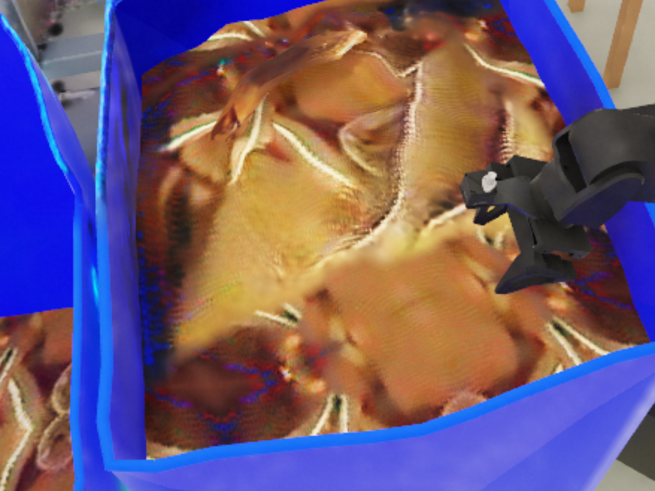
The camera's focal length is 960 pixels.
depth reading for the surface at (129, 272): 41.2 inches
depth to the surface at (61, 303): 64.0 inches
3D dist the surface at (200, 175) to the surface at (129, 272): 6.1 inches
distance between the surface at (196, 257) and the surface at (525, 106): 16.8 inches
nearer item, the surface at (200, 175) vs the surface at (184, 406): the surface at (184, 406)
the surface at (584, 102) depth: 42.1 inches
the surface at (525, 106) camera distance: 44.5 inches
